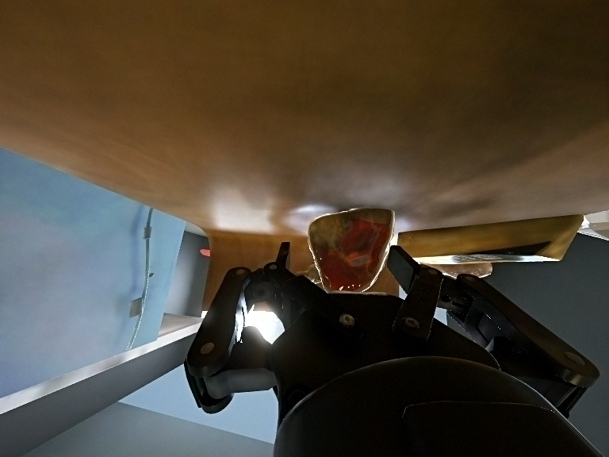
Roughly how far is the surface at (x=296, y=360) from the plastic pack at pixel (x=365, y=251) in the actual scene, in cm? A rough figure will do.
9 cm
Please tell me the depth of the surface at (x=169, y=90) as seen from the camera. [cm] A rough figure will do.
5 cm
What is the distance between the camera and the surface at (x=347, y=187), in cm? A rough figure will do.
10 cm
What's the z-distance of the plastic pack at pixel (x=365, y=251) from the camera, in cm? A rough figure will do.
13 cm
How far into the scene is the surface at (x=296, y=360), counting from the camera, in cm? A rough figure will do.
7 cm
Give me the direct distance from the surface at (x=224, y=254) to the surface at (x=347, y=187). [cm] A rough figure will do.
28 cm
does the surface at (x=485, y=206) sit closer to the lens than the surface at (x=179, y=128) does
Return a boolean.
false
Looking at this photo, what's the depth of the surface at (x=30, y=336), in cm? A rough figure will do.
33 cm
